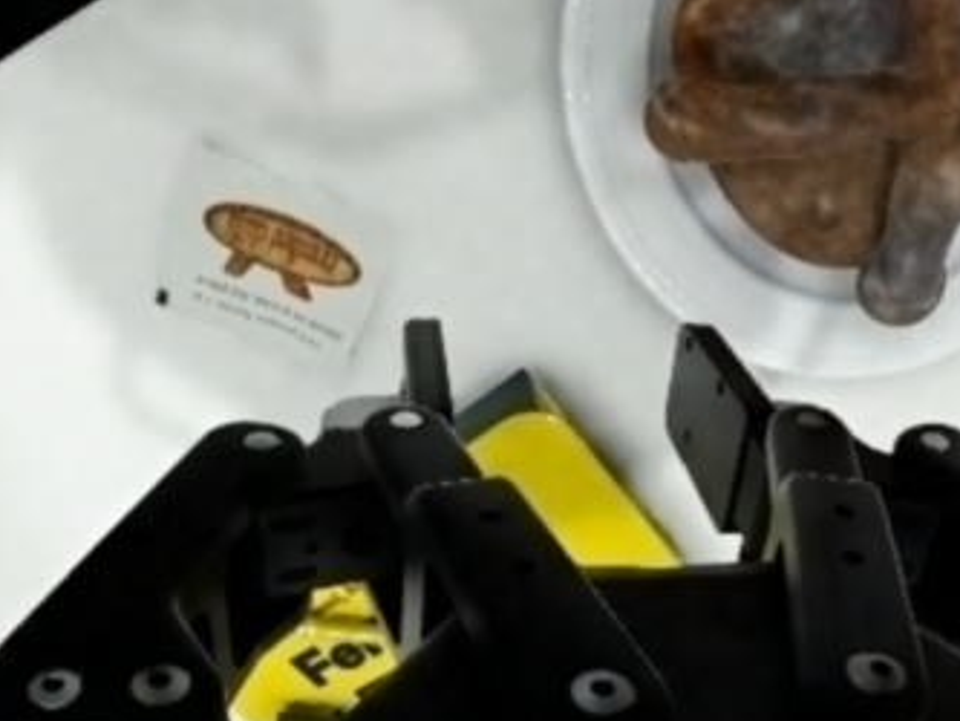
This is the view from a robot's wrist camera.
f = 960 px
The gripper-frame move from the fingertips to the dark brown bread at <912, 90> is 3.8 inches to the right, 1.9 inches up and 2.1 inches forward.
Distance from the claw tips to the pepper packet at <324, 286> is estimated at 4.5 inches.
Moving straight along its axis, the tool tip reaches the level of the spot at <802, 266> after 3.9 inches.
